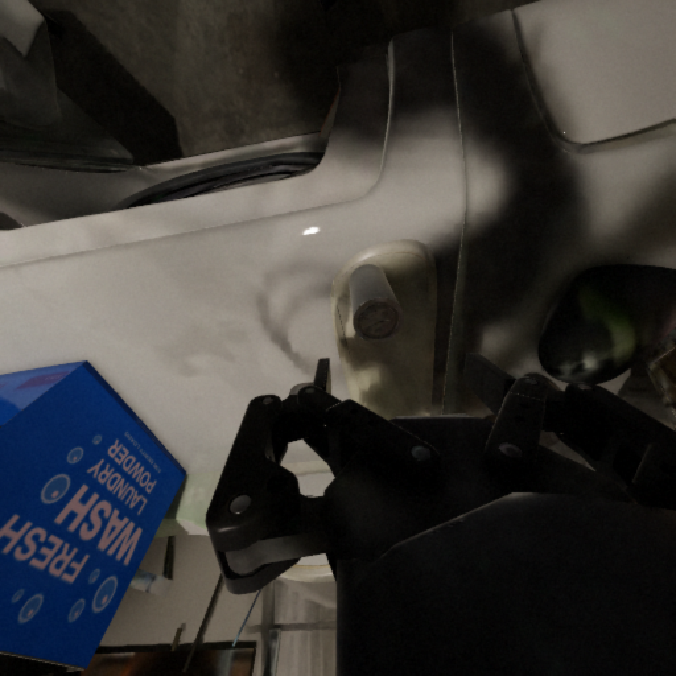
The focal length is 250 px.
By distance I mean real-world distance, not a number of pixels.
How far off is the spot at <391, 394> from the spot at <78, 442>?
Approximately 42.2 centimeters
Measure the straight-line distance from the spot at <115, 497> to the spot at <9, 143>.
Approximately 56.3 centimeters
Which lies at the greater depth: the spot at <544, 201> or the spot at <78, 442>?
The spot at <78, 442>
Distance of the spot at <391, 394> from the lens?
Approximately 37.2 centimeters
Measure the straight-line distance from the spot at <247, 215> to the spot at <395, 155>.
Approximately 16.3 centimeters
